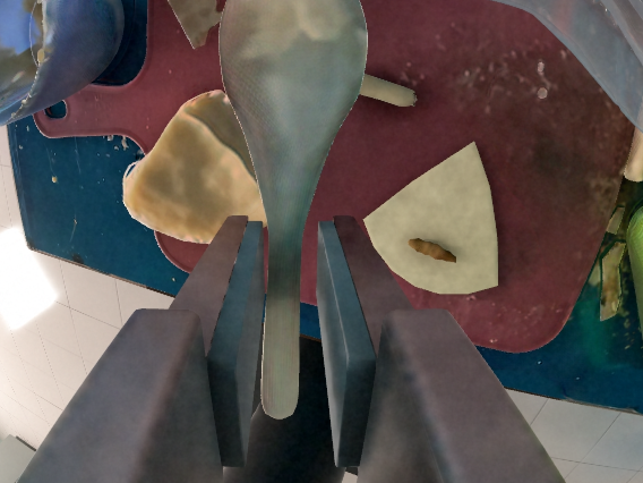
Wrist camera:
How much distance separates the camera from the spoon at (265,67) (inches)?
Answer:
3.3
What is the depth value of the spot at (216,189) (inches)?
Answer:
7.8
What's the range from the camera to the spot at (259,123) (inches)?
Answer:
3.3
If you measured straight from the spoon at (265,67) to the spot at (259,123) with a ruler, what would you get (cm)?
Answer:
1.4
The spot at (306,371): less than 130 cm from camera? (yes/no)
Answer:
yes
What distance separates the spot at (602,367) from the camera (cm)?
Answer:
20.2
